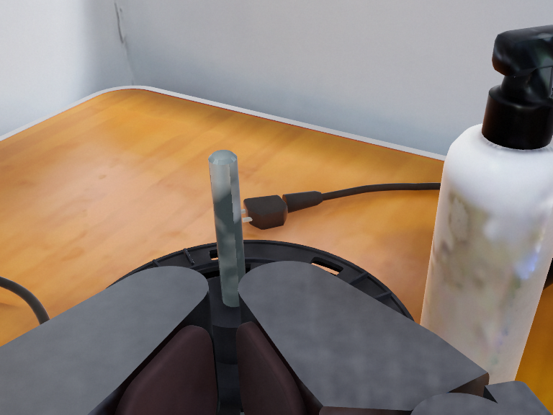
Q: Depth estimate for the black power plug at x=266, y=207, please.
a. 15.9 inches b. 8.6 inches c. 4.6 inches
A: a
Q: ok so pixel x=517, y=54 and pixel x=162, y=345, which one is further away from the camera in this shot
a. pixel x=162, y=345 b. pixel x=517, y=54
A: b
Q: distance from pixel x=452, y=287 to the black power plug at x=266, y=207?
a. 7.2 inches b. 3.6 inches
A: a
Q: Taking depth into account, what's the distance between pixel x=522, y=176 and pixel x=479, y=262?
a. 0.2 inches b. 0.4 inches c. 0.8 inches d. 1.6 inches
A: d
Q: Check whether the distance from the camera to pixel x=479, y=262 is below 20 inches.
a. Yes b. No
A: a
